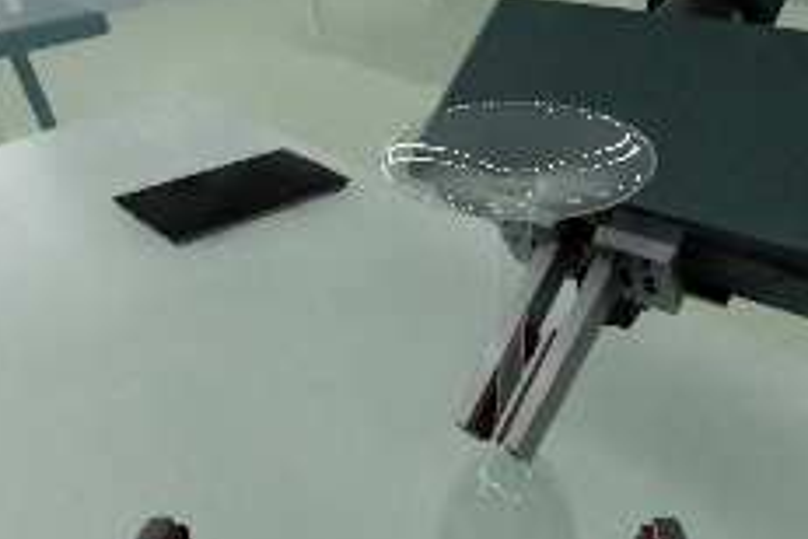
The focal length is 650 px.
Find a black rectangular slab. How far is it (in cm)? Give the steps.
Location: (166, 204)
Opposite edges: (140, 223), (330, 168)
Apparent size = √((330 − 140)² + (223 − 168)²) = 198 px
Actual size ≈ 20.2 cm
Distance = focal length × actual size / apparent size = 650 × 20.2 / 198 = 66.3 cm
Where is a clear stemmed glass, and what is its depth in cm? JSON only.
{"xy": [505, 502], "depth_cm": 21.7}
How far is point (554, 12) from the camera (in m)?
0.240
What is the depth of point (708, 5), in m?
0.225
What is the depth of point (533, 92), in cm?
22.9
